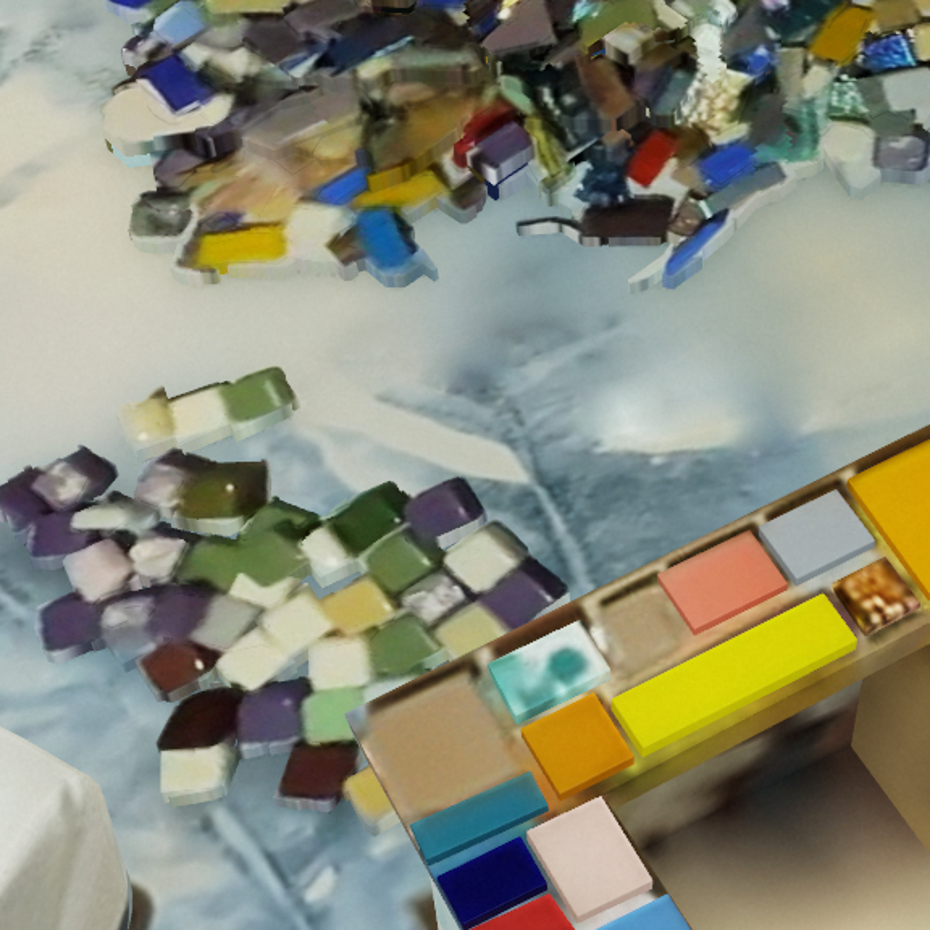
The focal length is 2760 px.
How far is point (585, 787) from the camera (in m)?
0.446
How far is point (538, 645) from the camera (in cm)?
46.0
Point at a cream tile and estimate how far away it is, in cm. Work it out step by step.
Location: (146, 438)
Endpoints: (124, 436), (169, 415)
Size in the image = sqrt((169 - 124)**2 + (436 - 415)**2) = 50 px
Physical size ~ 1.1 cm
Depth = focal length * physical size / size in the image = 2760 * 1.1 / 50 = 60.7 cm
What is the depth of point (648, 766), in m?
0.447
